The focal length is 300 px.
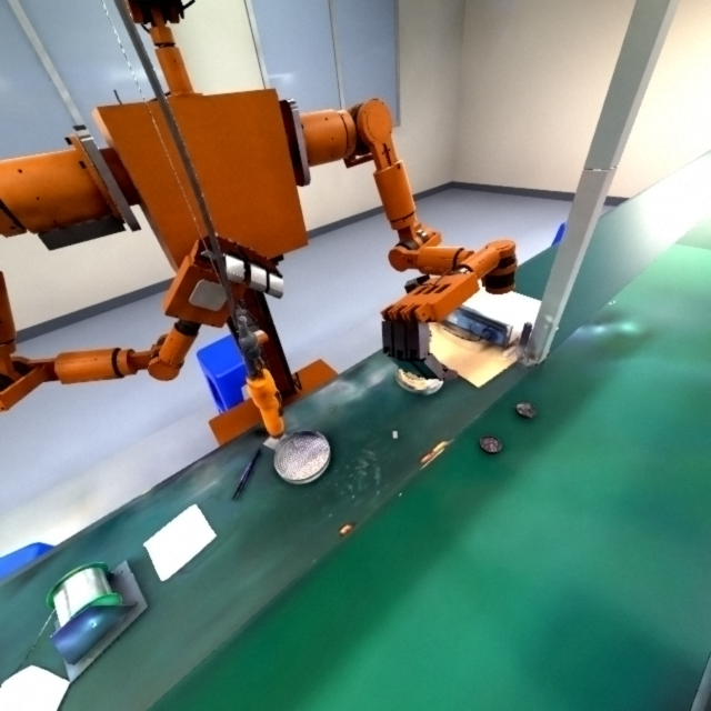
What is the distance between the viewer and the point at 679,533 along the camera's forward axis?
1.493ft

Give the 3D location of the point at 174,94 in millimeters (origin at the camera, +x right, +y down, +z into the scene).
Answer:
(-318, -459, 533)

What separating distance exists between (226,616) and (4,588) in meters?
0.400

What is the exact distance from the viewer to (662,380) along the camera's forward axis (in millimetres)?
674

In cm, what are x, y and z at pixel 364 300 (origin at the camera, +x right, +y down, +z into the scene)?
(8.0, -46.8, 257.3)

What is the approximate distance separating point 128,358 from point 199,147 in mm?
476

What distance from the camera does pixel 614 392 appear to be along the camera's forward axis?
2.178 feet

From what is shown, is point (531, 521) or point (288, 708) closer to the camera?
point (288, 708)

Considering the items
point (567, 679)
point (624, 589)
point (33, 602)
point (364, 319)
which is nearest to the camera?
point (567, 679)

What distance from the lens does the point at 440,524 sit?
502 mm

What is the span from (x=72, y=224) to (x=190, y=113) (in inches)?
10.93

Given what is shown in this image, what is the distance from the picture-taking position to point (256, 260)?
512 millimetres

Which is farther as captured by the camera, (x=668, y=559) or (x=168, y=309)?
(x=168, y=309)

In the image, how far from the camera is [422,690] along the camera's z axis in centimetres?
36.5

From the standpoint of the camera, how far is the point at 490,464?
0.571 metres

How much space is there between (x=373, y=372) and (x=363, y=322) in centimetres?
154.5

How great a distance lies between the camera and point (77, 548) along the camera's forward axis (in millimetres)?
540

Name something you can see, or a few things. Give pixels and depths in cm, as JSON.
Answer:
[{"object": "solder reel stand", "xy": [81, 609], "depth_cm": 40.4}, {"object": "white paper sheet", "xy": [186, 534], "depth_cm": 53.4}, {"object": "round grey screw tray", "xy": [301, 440], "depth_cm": 65.3}]
